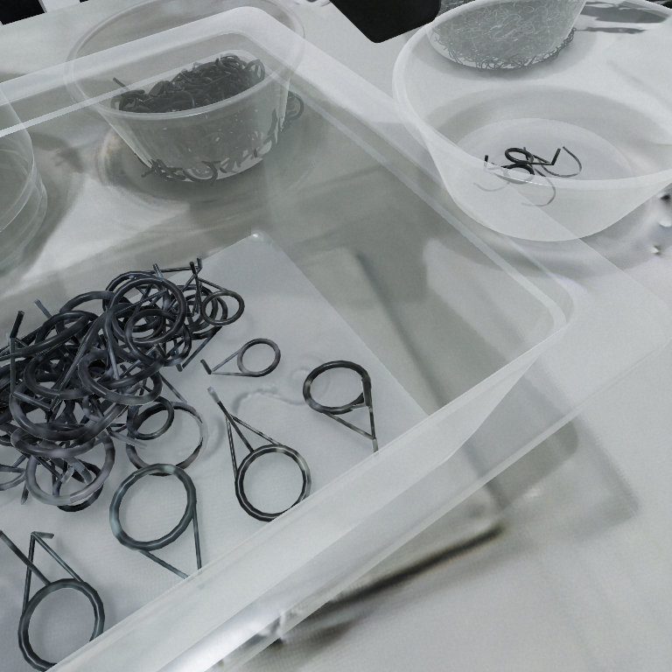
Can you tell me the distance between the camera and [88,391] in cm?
16.4

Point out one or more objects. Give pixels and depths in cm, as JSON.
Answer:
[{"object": "dark hardware", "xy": [115, 521], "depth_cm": 15.8}]

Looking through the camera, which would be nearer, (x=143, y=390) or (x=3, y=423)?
(x=3, y=423)

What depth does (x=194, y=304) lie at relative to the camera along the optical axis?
7.46 inches

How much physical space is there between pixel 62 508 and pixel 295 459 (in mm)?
70

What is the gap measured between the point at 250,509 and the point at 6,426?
0.252 ft

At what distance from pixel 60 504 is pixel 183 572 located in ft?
0.133

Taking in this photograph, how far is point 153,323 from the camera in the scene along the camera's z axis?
0.187m

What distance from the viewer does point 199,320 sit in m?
0.196

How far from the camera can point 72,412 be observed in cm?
17.5

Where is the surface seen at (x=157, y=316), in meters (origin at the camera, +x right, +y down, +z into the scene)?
(-0.060, -0.007, 0.187)

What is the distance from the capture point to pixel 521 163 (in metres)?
0.224

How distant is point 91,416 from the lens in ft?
0.549

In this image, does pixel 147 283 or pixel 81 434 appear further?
pixel 147 283

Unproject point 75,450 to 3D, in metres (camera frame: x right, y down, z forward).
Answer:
(-0.073, 0.032, 0.154)

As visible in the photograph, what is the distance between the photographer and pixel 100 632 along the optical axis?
5.57 inches

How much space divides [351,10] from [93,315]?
4.95 inches

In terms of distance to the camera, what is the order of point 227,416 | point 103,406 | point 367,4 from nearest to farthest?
point 367,4 < point 227,416 < point 103,406
